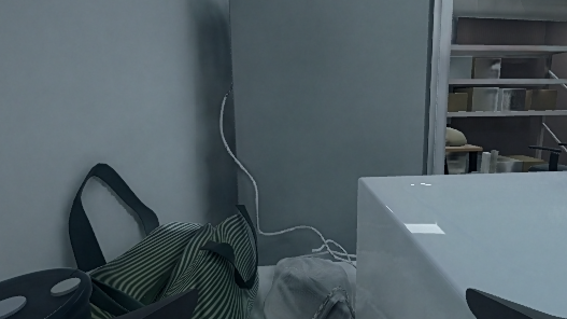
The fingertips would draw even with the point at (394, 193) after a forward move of 7.2 inches.
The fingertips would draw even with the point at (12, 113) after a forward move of 4.7 inches.
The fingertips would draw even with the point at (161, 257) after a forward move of 9.9 inches.
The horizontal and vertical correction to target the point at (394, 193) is 3.2 inches to the right and 0.5 inches up.
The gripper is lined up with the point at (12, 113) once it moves 11.5 inches to the left and 3.7 inches up.
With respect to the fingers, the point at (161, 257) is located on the left.
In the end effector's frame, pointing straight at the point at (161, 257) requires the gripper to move down.
